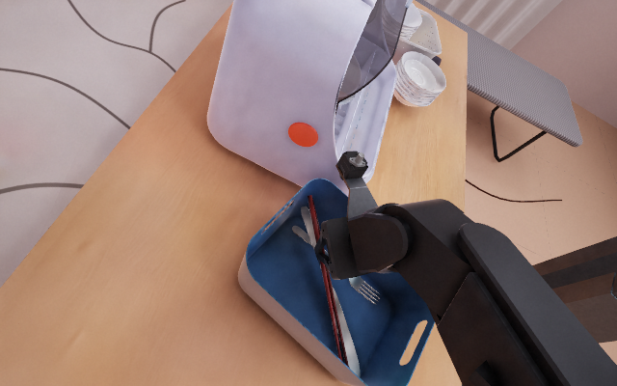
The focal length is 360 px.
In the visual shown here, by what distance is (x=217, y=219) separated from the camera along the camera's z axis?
51.5 centimetres

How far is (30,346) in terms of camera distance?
371 mm

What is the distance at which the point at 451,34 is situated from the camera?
3.534ft

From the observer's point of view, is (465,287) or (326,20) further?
(326,20)

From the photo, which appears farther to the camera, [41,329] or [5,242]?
[5,242]

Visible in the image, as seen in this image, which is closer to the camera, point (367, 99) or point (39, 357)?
point (39, 357)

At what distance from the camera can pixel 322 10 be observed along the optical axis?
1.217ft

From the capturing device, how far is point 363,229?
351 mm

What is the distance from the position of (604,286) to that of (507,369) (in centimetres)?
42.4

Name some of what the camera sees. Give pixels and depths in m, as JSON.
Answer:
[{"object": "table knife", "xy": [348, 339], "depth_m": 0.491}, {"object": "table fork", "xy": [359, 283], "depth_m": 0.550}, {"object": "white bowl", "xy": [417, 56], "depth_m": 0.791}]

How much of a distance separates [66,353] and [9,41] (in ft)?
1.830

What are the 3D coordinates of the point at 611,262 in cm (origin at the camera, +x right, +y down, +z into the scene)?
(46.9, 10.8, 55.6)

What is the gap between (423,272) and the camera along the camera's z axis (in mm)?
300

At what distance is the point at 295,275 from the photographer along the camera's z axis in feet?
1.700

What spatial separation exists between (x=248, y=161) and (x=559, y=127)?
1.939 m

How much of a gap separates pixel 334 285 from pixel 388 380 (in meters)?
0.149

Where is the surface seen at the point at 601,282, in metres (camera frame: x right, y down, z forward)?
(0.420, 0.128, 0.516)

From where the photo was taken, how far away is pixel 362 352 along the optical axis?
0.502 metres
